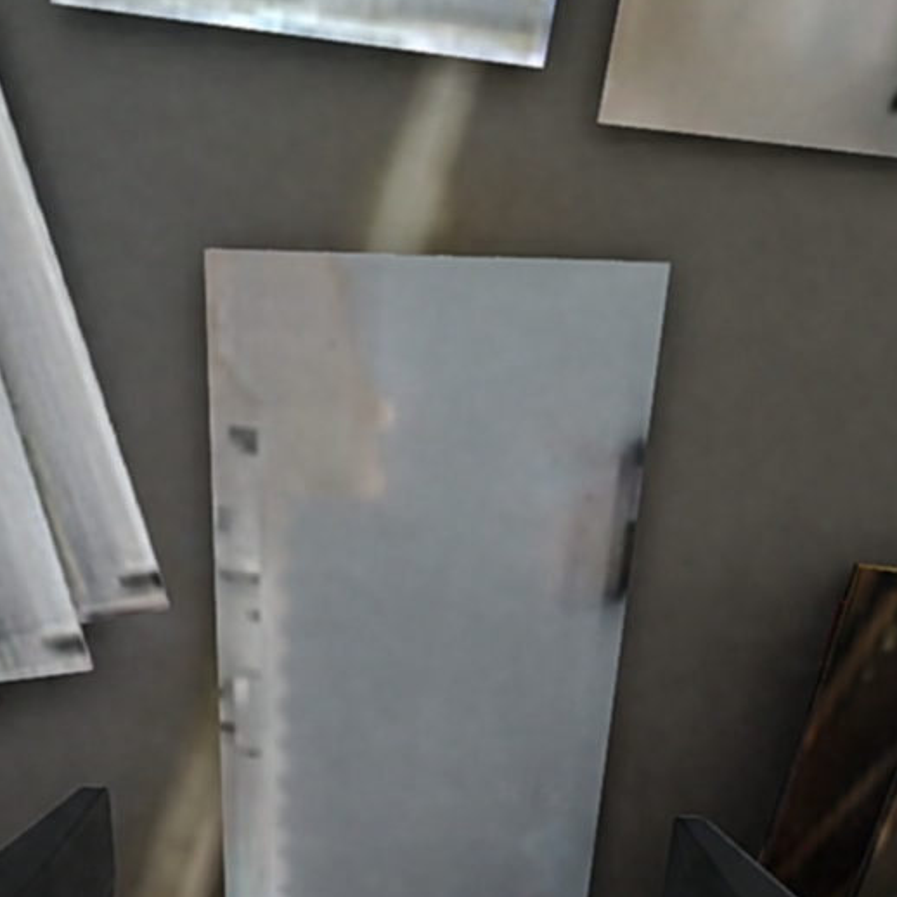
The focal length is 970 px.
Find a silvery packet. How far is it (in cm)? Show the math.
Pixel: (364, 868)
Edges: (216, 645), (617, 657)
Size in the image = √((617 − 216)² + (657 − 645)²) = 401 px
Real size ≈ 4.8 cm
Depth = focal length × real size ÷ size in the image = 970 × 4.8 ÷ 401 = 11.6 cm
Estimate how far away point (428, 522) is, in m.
0.109
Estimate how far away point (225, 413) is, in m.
0.106
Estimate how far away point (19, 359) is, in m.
0.106
